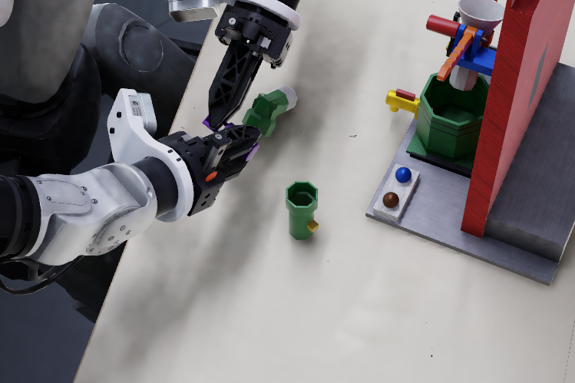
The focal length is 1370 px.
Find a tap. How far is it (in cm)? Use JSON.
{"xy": [391, 100], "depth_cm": 127.9}
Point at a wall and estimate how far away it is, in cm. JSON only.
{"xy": [531, 206], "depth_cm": 120.7}
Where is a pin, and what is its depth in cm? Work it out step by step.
Pixel: (439, 26)
Edge pixels: (426, 20), (457, 31)
Span in pixels = sqrt((457 - 426)^2 + (31 - 20)^2) = 33 px
Physical span: about 2.8 cm
Depth = focal length * physical span / span in pixels = 1370 * 2.8 / 33 = 116.2 cm
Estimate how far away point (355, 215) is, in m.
1.253
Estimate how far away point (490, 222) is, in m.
1.207
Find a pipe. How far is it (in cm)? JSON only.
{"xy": [301, 219], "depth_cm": 121.0}
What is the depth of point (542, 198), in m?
1.211
